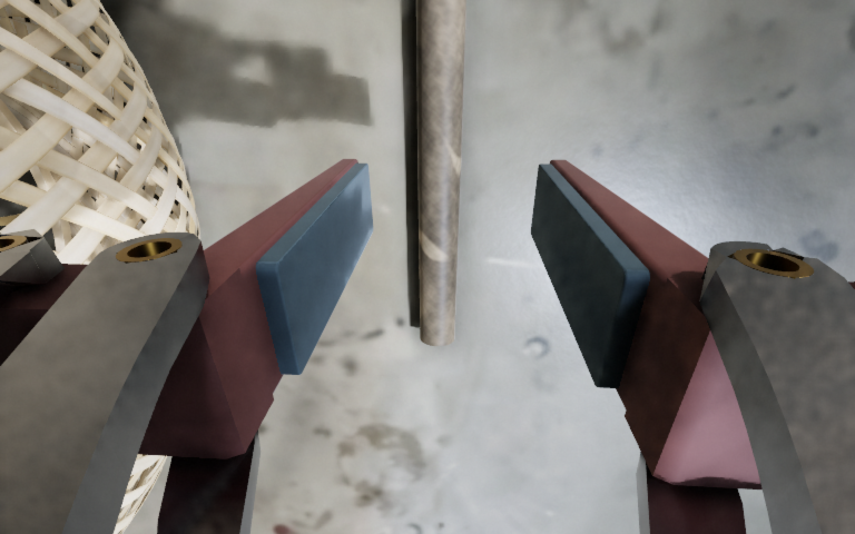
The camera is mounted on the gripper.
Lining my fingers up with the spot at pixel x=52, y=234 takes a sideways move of 22.8 cm left.
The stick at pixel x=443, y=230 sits 9.8 cm from the gripper's fingertips.
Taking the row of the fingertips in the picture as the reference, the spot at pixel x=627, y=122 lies above it.
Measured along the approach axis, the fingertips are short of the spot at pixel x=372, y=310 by 9.5 cm.
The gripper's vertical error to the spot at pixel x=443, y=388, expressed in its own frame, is 15.8 cm down.
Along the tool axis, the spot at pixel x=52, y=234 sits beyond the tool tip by 8.9 cm.
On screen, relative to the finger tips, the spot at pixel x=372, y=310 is lower.
